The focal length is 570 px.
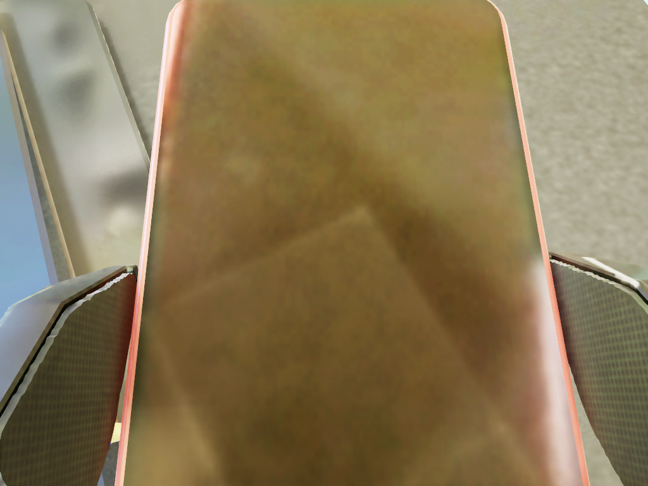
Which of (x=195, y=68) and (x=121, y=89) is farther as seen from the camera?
(x=121, y=89)

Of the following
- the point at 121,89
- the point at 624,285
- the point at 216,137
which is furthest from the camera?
the point at 121,89

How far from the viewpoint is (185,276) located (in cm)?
10.1

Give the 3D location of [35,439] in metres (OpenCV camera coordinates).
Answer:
(-0.034, 0.023, 0.067)

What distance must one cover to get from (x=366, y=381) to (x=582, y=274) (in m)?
0.04

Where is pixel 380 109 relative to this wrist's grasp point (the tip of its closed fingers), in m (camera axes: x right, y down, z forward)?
(0.007, -0.033, 0.004)

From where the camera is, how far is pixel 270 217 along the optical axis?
0.10m

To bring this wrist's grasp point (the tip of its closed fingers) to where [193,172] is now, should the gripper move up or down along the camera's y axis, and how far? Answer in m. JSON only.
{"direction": "up", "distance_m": 0.020}

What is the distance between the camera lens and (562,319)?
102mm

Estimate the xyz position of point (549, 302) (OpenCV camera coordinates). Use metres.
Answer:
(0.040, 0.010, 0.100)

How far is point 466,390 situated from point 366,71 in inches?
2.62

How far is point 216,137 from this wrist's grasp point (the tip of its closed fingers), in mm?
37

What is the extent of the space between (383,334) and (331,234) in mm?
21

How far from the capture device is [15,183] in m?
0.16

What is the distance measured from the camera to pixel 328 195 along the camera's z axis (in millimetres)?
107

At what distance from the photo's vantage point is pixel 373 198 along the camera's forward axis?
0.11 meters

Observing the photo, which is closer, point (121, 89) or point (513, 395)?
point (513, 395)

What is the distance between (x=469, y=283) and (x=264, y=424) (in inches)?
1.69

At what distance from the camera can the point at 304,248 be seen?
0.10 metres

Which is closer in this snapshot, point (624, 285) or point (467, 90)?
point (624, 285)

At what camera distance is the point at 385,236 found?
10.5cm

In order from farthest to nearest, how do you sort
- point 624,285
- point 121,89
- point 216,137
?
point 121,89
point 216,137
point 624,285

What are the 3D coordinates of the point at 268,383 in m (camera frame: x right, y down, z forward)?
(-0.009, 0.023, 0.094)

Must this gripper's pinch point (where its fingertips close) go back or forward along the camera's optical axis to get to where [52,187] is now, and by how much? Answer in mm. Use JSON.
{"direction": "forward", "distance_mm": 81}

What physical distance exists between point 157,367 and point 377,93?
0.07 meters

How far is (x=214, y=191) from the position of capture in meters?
0.11

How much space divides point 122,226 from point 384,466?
0.427 feet
